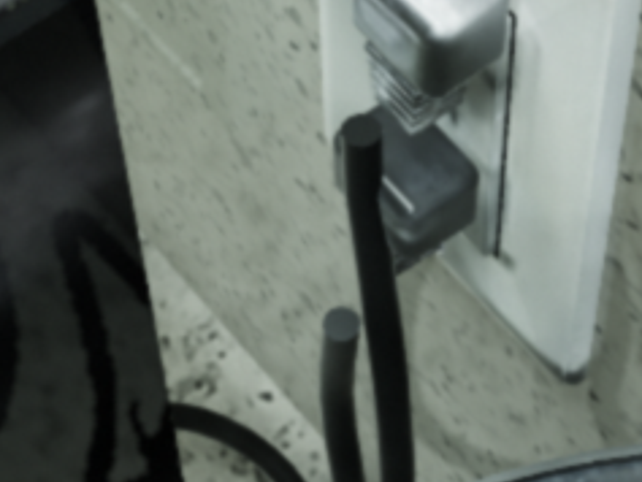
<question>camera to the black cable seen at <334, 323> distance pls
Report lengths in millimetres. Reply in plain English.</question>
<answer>The black cable seen at <334, 323> appears at a camera distance of 408 mm.</answer>
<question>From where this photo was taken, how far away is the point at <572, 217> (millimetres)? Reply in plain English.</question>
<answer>The point at <572, 217> is at a depth of 375 mm.</answer>
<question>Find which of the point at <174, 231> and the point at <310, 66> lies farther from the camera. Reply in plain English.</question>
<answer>Ranking the point at <174, 231> and the point at <310, 66> by depth, the farther comes out as the point at <174, 231>.</answer>
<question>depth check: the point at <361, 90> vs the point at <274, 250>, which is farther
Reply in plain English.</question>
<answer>Between the point at <361, 90> and the point at <274, 250>, the more distant from the lens is the point at <274, 250>.</answer>
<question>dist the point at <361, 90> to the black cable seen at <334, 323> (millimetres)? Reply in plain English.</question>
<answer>The point at <361, 90> and the black cable seen at <334, 323> are 42 mm apart.</answer>
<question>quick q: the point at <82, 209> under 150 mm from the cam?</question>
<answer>nope</answer>
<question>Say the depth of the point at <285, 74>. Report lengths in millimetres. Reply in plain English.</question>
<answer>The distance from the camera to the point at <285, 74> is 461 mm.</answer>
